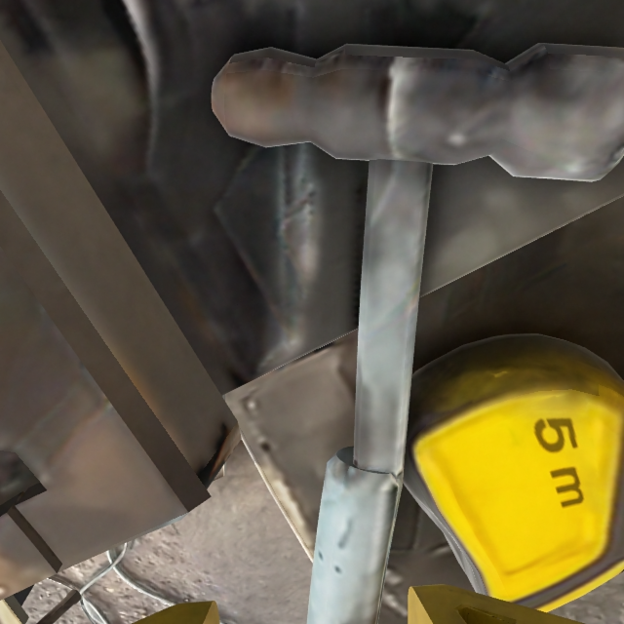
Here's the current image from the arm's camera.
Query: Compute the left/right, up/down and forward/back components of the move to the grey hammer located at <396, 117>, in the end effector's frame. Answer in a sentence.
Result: In the tool frame, the offset from the fingertips to the grey hammer located at <396, 117> is 20 millimeters right, 60 millimeters up and 75 millimeters forward.
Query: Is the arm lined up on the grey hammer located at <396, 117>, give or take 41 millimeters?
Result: no
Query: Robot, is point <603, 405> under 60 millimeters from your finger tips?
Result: no
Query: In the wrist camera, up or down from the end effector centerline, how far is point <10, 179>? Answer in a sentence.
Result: Measured in the wrist cam image, point <10, 179>'s vertical distance from the end effector's aim line is 47 millimeters up.
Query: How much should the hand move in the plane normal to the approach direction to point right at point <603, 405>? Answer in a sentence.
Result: The alignment correction needed for point <603, 405> in the gripper's frame is 86 millimeters right and 20 millimeters down.
